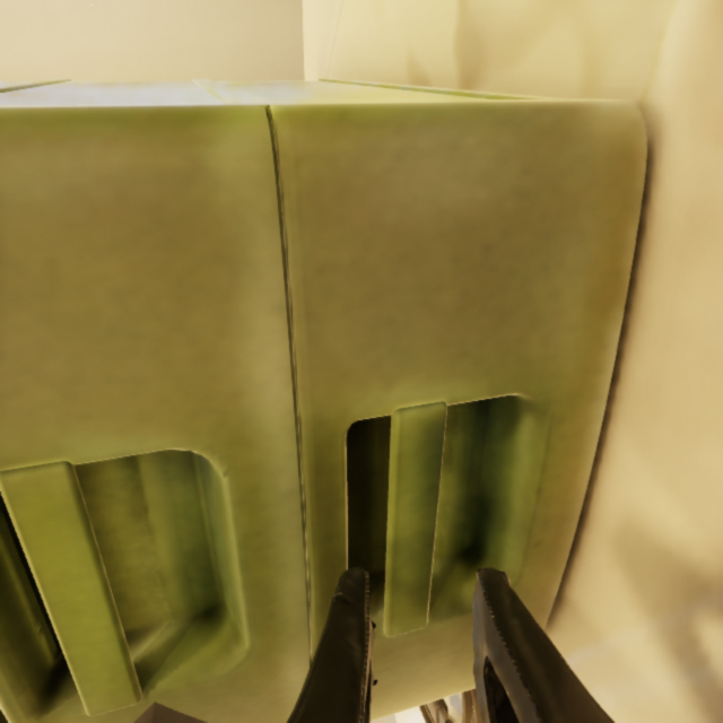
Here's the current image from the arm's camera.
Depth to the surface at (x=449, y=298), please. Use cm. 9.3
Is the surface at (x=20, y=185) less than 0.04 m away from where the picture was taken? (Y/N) N
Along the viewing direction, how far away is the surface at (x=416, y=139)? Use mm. 84
